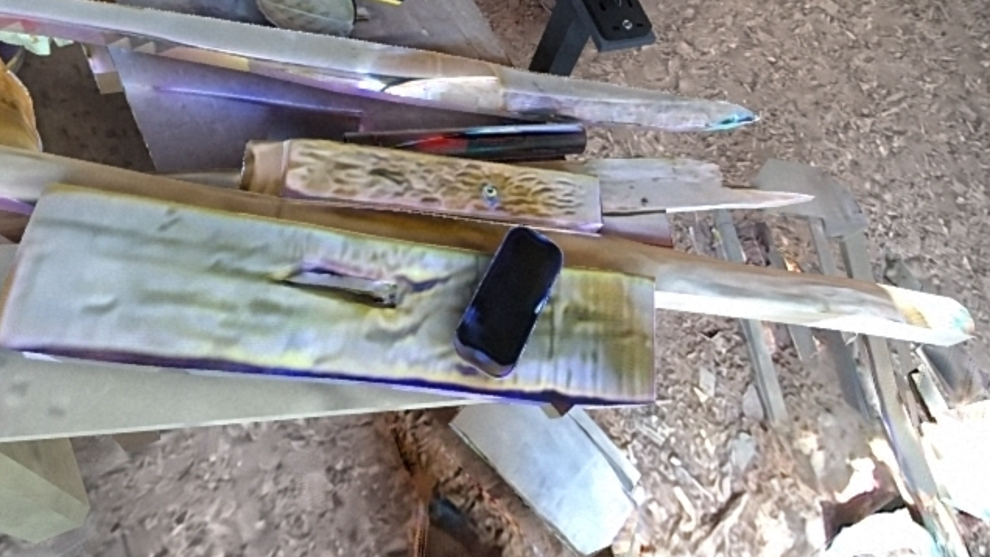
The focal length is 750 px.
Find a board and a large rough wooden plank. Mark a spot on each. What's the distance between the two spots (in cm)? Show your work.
Board: at (41, 395), depth: about 49.6 cm
Large rough wooden plank: at (293, 279), depth: about 54.1 cm
Gap across the image: about 16.8 cm
Depth gap = 54.1 - 49.6 = 4.5 cm
Distance = sqrt(gap across the image^2 + depth gap^2) = sqrt(16.8^2 + 4.5^2) = 17.4 cm
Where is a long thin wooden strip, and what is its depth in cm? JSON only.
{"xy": [509, 89], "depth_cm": 78.2}
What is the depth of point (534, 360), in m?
0.57
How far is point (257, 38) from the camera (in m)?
0.71
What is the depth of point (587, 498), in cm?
138.7
